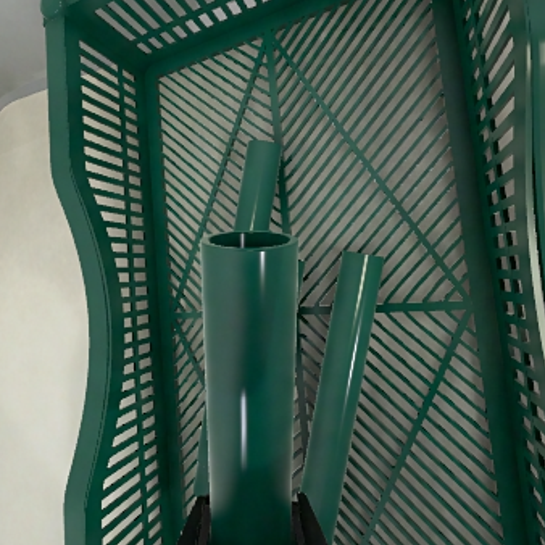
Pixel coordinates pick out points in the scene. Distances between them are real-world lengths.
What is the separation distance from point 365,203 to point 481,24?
87 mm

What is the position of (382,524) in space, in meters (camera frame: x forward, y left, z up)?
(0.185, -0.055, -0.127)

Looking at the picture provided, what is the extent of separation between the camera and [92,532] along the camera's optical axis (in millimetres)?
182

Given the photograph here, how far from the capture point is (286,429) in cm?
7.6

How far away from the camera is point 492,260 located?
0.159m

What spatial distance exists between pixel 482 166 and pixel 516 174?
33 mm

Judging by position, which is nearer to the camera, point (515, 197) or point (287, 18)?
point (515, 197)

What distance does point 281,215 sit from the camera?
198 mm

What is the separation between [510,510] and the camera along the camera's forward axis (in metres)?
0.165

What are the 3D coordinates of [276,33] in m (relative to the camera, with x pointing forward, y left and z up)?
(0.197, -0.001, 0.149)

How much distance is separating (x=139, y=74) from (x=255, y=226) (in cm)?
15.3

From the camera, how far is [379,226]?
17.9 cm

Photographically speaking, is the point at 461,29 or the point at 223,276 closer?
the point at 223,276

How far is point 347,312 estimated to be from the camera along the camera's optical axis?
16.4 cm

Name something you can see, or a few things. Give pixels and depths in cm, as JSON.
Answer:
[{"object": "green pole", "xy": [245, 292], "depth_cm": 6.2}]

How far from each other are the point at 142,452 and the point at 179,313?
0.087 meters

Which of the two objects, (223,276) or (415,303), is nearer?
(223,276)

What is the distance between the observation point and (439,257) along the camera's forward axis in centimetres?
17.1
